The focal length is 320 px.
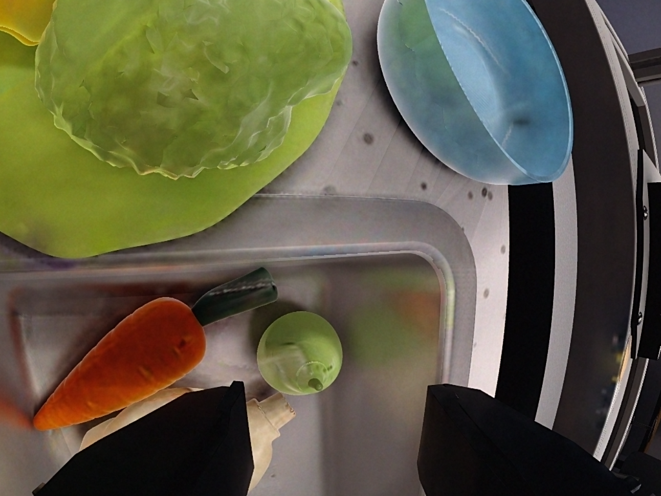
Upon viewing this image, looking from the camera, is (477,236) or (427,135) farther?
(477,236)

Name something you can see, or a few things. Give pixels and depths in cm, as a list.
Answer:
- orange carrot (166, 323): 9.1 cm
- bowl (432, 58): 5.5 cm
- green toy (282, 359): 10.3 cm

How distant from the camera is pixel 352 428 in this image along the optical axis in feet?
0.425

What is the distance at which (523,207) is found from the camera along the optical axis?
34.8cm

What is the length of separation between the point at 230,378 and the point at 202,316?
0.135 feet

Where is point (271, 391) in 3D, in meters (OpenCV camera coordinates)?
(-0.028, 0.067, 0.136)

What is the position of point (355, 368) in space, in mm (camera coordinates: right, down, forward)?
(11, 50, 126)

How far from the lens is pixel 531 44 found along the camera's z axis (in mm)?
84

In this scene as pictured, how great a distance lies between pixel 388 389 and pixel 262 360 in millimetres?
49

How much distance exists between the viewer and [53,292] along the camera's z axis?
0.301 feet

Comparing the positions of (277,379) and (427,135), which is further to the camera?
(277,379)

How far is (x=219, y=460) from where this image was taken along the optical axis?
0.041 m

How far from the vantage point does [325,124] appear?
7.2 centimetres

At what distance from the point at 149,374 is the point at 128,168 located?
0.235 ft

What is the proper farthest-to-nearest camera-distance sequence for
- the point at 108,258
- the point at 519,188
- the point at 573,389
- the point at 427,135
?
1. the point at 519,188
2. the point at 573,389
3. the point at 427,135
4. the point at 108,258

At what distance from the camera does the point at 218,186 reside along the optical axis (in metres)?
0.054

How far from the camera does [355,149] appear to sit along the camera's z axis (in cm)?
7.6

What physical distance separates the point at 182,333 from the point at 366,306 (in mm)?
68
